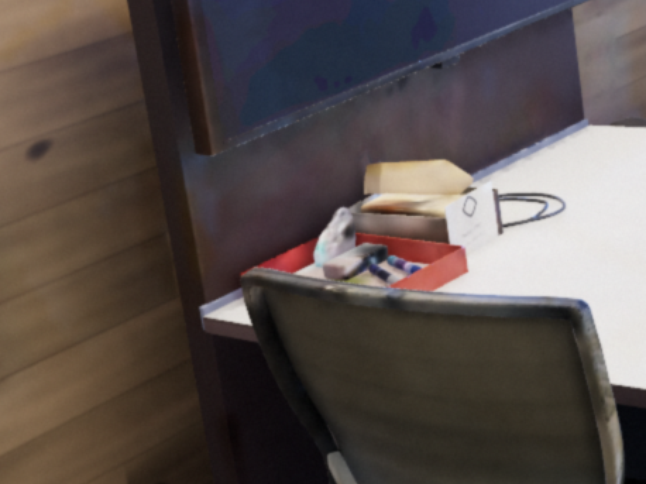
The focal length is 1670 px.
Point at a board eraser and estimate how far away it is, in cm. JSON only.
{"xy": [353, 261], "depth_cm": 283.0}
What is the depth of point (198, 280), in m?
2.79
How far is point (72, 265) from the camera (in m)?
2.97
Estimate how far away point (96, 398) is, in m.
3.03
